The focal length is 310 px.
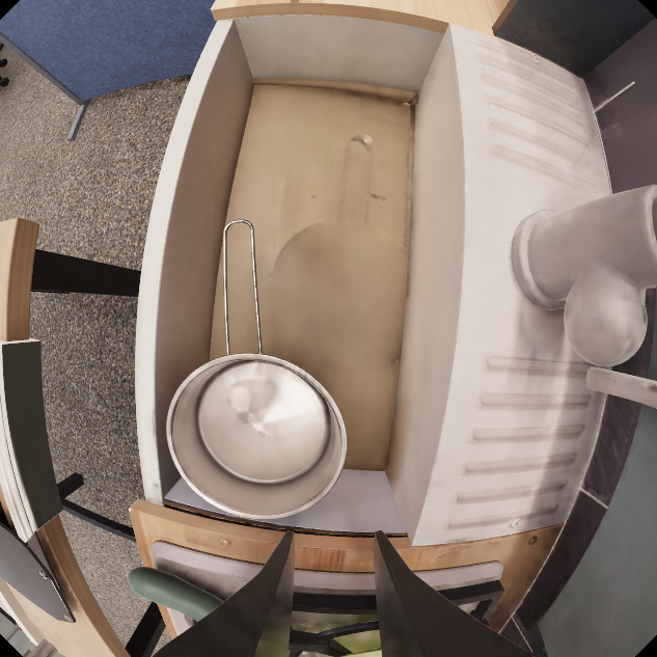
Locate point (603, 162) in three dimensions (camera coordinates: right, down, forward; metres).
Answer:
(0.181, -0.109, 0.125)

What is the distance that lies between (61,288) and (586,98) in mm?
465

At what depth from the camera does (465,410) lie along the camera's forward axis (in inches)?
5.20

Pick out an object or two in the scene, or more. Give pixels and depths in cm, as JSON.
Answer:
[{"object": "green cucumber", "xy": [186, 595], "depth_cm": 10.8}]

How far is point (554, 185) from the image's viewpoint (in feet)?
0.41

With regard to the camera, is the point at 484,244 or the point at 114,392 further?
the point at 114,392

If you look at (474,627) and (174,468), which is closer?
(474,627)

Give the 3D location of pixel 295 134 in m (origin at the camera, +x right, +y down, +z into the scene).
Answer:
(-0.027, -0.159, 0.219)

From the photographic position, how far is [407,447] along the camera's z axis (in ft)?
0.59

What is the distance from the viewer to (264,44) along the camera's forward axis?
161mm

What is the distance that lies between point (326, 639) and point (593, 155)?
33.4cm

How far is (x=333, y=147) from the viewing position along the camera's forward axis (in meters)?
0.22

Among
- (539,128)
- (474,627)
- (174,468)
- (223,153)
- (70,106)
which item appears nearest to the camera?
(474,627)

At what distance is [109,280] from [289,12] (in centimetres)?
31.7

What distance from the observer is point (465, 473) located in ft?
0.44

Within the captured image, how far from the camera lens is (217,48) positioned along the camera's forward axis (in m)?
0.13

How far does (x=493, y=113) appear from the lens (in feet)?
0.41

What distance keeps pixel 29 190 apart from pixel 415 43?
4.030 ft
